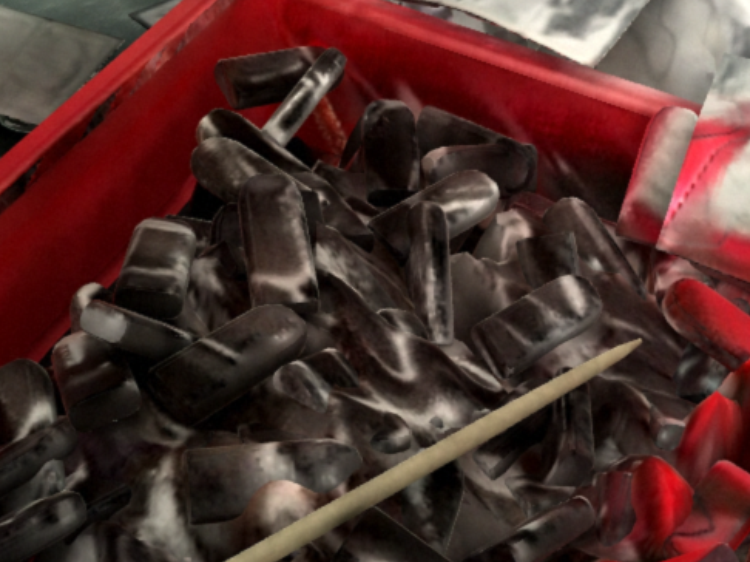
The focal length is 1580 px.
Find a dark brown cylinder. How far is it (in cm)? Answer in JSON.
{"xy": [270, 250], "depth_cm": 42.8}
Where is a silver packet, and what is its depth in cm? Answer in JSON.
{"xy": [11, 62], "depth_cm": 56.2}
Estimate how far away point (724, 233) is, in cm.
47.0
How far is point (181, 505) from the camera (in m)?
0.381
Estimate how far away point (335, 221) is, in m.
0.467
